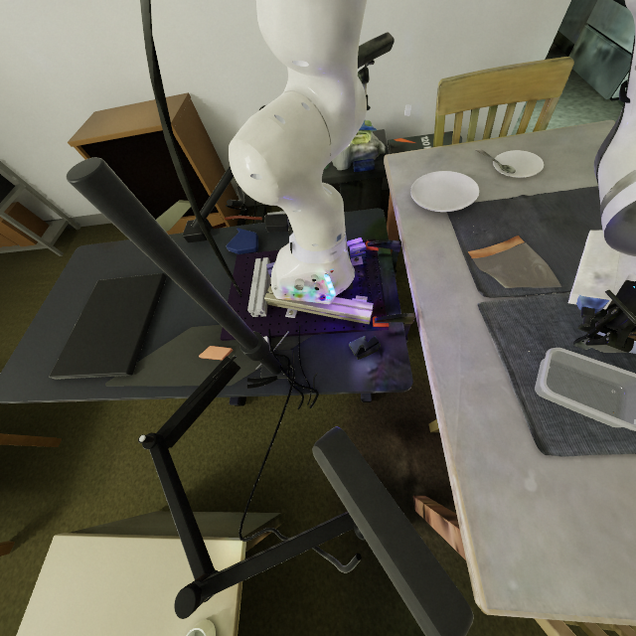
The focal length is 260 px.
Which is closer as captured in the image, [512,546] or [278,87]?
[512,546]

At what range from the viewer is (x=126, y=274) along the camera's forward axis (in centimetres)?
91.2

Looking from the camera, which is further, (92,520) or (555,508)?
(92,520)

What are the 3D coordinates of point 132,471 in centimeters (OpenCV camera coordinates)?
(-92.7, 76.8, 129.6)

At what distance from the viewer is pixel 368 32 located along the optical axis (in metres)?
1.27

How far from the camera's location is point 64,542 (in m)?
0.79

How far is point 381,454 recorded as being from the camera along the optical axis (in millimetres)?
1162

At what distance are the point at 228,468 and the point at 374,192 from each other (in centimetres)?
173.5

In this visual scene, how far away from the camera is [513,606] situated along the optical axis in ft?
1.28

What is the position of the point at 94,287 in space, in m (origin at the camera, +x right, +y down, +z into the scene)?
(-0.751, -0.102, 0.872)

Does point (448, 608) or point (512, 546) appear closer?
point (448, 608)

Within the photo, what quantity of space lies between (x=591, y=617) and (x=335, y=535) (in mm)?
417

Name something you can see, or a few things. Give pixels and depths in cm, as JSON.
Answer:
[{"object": "chair", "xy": [480, 95], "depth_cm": 92.1}, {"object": "laptop computer", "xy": [136, 298], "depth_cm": 81.7}, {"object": "large white plate", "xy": [448, 194], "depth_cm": 81.2}, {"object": "blue case", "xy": [249, 240], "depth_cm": 86.2}, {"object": "clear container", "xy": [568, 382], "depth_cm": 51.6}]

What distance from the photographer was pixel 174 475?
396 mm

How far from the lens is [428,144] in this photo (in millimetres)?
1460

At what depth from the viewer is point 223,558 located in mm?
711

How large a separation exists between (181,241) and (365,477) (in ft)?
3.25

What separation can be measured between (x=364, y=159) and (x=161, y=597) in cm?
194.5
